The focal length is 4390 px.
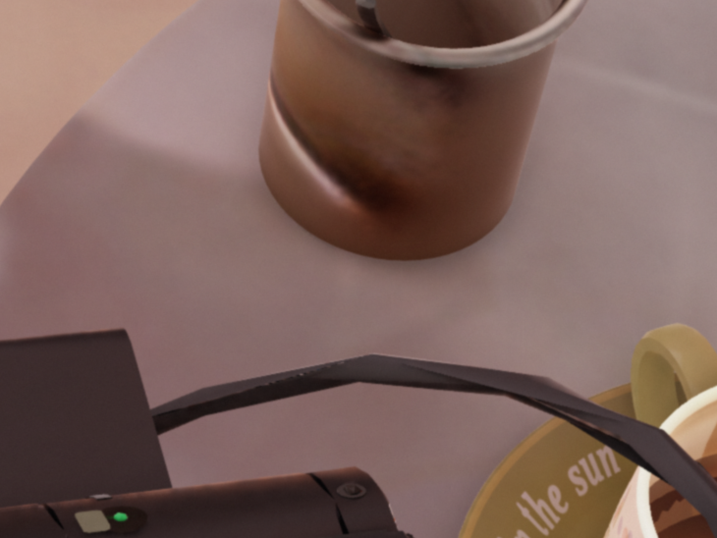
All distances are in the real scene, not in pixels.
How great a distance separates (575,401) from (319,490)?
14.7 cm

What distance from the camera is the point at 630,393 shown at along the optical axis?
112.2 centimetres

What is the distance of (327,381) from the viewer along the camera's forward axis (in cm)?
80.0

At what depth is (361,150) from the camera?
1137 millimetres

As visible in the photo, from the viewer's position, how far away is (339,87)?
1.125m

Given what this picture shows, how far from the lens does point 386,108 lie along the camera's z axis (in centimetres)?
112.3

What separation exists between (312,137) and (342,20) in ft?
0.162

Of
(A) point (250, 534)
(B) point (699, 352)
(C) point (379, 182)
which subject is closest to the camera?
(A) point (250, 534)

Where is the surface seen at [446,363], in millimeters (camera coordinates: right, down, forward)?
(16, 17, 798)

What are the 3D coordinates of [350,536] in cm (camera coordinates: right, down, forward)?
(-0.1, 3.9, 64.2)

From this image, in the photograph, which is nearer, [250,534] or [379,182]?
[250,534]

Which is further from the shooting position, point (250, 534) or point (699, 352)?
point (699, 352)

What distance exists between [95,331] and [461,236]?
43.3 centimetres

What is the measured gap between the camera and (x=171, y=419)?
0.795 m

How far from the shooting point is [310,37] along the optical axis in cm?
112.3

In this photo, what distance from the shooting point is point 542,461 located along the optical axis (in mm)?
1105

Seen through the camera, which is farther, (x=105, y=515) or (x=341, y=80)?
(x=341, y=80)

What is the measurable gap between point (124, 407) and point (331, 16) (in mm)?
388

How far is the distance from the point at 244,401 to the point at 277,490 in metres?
0.148

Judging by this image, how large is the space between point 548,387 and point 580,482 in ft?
1.040

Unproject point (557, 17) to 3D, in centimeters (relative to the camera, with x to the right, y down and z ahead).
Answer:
(5.1, -6.4, 111.7)

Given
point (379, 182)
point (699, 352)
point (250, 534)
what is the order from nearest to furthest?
1. point (250, 534)
2. point (699, 352)
3. point (379, 182)

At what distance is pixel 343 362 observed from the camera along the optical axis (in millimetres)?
799
